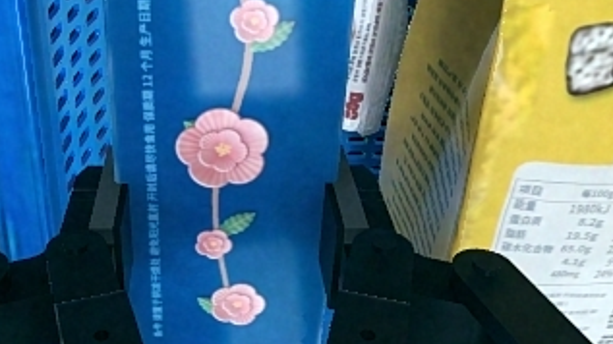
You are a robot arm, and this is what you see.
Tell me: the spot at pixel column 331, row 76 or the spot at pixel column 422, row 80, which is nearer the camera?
The spot at pixel column 331, row 76.

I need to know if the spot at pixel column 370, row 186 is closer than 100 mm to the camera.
No.

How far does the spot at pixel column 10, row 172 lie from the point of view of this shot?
207 mm.

